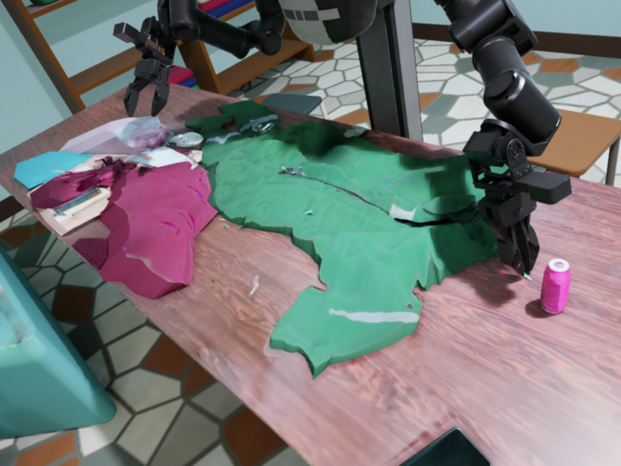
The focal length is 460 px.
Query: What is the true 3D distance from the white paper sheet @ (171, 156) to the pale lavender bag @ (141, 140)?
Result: roughly 141mm
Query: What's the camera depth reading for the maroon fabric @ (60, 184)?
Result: roughly 1554mm
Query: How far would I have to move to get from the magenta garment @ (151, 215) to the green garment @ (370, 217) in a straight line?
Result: roughly 605mm
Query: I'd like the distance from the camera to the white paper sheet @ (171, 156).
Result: roughly 1615mm
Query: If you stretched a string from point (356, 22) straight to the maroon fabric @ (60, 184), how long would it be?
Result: roughly 1102mm
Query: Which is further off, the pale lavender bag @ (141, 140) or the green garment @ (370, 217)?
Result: the pale lavender bag
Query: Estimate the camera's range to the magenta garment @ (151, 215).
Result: roughly 1275mm
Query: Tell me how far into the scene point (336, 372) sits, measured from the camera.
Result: roughly 834mm
